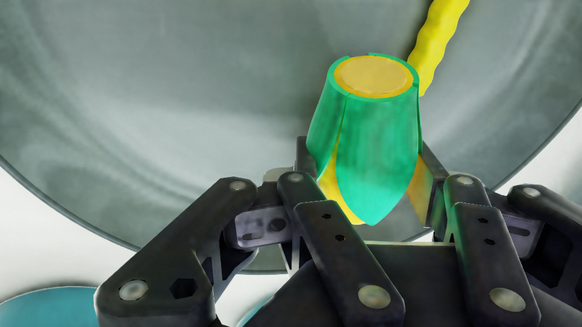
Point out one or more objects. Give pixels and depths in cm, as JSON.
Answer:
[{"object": "toy corn", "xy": [368, 180], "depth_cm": 13.7}]

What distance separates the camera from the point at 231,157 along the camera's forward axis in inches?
7.30

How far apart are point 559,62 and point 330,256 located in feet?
0.535

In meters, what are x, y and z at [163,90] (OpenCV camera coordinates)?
(-0.052, -0.030, 0.159)

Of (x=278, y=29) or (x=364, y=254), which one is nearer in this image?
(x=364, y=254)

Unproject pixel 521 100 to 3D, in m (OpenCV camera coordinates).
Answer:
(0.114, -0.031, 0.190)

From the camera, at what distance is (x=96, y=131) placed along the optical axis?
16.0cm

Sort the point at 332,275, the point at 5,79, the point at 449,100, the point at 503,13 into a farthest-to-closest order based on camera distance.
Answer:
the point at 449,100 → the point at 503,13 → the point at 5,79 → the point at 332,275

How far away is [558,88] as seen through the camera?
0.179 metres

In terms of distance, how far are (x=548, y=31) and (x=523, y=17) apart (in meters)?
0.013

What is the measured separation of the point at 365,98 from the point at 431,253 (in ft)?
0.169

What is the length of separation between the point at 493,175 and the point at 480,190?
0.290 ft

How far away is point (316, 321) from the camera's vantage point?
0.076 m

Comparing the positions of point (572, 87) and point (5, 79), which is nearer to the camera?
point (5, 79)

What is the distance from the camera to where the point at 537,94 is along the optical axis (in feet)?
0.608

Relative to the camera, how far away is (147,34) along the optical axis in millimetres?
146

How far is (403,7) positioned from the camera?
0.531 feet

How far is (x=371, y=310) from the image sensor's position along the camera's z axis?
7.0 centimetres
